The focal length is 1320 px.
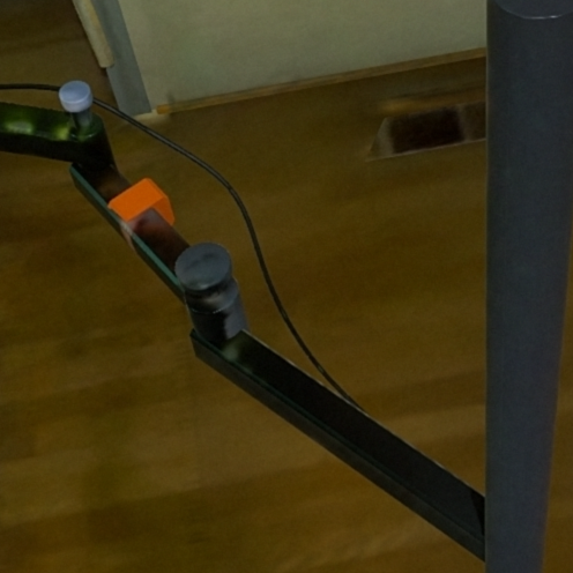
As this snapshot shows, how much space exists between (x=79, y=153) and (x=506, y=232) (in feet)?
1.307

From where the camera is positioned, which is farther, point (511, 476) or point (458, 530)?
point (458, 530)

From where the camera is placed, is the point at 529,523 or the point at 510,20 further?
the point at 529,523

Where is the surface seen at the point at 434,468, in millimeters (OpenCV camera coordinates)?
(79, 97, 702)

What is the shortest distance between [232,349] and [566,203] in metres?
0.346

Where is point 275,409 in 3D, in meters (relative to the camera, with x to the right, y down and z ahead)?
(-0.006, 0.070, 0.755)

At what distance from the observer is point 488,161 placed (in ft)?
1.424

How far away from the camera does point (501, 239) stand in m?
0.456

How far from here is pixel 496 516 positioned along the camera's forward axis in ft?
2.074

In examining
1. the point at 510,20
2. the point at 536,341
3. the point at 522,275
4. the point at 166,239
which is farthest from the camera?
the point at 166,239

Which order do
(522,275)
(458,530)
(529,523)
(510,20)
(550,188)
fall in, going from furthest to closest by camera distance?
(458,530) > (529,523) > (522,275) > (550,188) > (510,20)

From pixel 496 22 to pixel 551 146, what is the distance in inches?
2.02

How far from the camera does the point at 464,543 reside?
0.698 metres

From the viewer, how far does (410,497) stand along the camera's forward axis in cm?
70.5

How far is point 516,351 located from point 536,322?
21mm

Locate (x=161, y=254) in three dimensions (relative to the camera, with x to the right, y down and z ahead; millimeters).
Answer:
(-72, -18, 765)

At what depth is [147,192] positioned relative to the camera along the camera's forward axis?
788 mm

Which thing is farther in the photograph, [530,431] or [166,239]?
[166,239]

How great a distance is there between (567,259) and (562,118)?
8.2cm

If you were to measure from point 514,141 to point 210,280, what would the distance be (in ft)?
1.082

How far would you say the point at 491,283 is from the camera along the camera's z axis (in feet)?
1.589

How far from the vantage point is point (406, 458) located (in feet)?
2.320

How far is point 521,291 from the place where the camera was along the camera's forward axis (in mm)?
474
